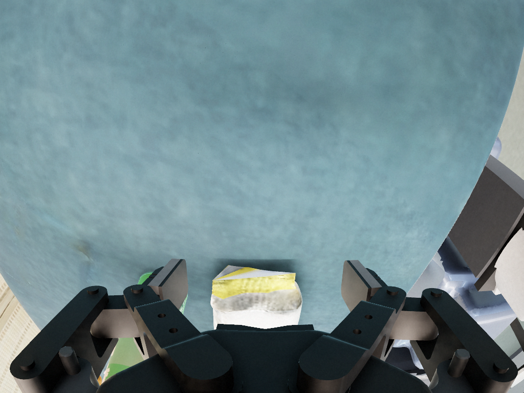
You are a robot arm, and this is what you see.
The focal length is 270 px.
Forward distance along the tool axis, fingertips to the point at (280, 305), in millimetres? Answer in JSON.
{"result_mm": 112}
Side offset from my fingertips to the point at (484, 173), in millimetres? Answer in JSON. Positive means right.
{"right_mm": 345}
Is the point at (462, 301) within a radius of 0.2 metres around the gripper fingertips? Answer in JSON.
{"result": false}
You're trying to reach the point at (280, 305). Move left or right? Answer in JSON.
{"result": "right"}
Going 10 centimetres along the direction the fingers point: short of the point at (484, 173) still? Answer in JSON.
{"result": true}
